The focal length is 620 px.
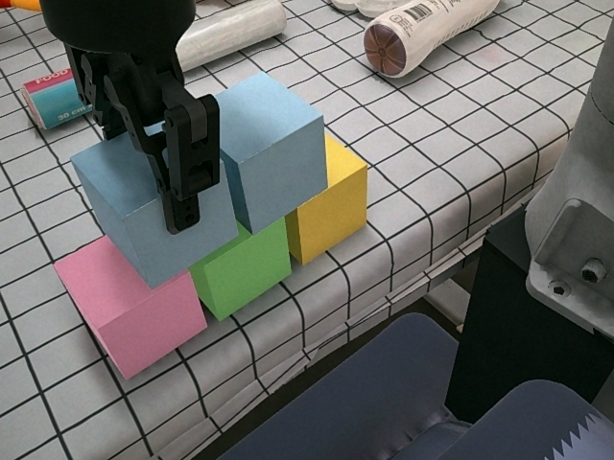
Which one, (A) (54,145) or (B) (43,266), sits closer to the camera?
(B) (43,266)

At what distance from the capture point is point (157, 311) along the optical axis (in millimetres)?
423

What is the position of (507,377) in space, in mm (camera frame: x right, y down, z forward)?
(198, 145, 610)

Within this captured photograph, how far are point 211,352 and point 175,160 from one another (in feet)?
0.630

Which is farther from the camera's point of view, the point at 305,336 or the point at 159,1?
the point at 305,336

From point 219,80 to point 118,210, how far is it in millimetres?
368

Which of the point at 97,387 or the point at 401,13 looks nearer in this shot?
the point at 97,387

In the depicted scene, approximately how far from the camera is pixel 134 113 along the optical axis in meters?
0.324

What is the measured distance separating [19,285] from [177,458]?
19.4 cm

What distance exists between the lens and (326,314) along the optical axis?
1.664 feet

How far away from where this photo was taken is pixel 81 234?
0.544 meters

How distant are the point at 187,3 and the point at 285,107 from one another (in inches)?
5.10

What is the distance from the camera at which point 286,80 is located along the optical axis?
67.8 centimetres

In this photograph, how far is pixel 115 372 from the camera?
0.449m

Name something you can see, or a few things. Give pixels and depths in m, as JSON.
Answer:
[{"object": "white drink bottle", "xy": [396, 52], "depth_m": 0.629}]

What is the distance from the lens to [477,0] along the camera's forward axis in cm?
67.9

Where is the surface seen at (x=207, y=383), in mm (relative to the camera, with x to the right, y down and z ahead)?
(-73, 113, 456)

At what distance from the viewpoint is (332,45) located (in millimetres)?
719
